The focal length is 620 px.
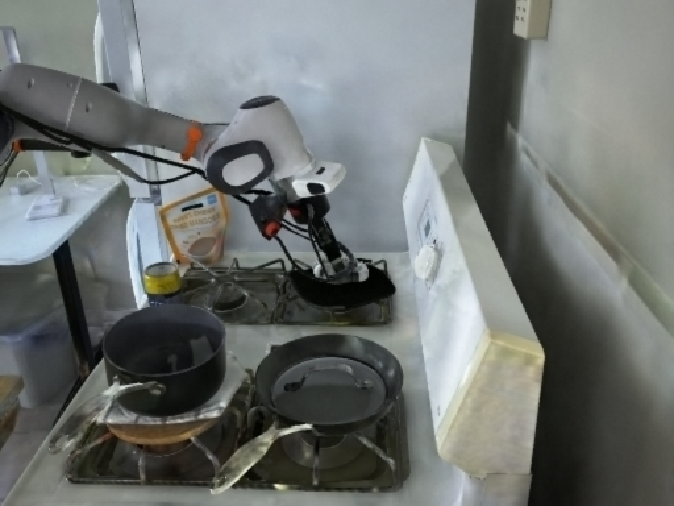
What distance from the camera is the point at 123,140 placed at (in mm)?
975

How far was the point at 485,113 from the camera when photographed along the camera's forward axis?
1670mm

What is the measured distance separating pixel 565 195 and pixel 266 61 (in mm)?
642

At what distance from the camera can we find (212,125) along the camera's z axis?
1.108 m

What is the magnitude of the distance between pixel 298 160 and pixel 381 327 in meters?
0.337

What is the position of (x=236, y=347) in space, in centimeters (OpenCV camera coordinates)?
(-17.5, 16.4, 107.4)

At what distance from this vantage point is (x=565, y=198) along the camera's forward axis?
3.363 feet

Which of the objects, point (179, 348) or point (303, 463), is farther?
point (179, 348)

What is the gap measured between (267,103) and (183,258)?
0.497m

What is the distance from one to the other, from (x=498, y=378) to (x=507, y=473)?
125 millimetres

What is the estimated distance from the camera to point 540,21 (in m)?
1.101

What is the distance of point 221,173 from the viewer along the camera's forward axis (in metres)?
1.005

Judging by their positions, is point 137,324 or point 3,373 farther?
point 3,373

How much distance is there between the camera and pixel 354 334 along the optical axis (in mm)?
1106

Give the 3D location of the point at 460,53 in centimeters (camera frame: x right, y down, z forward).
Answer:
(24.5, -39.7, 123.0)

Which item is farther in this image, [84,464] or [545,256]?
[545,256]

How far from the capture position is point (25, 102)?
2.911ft
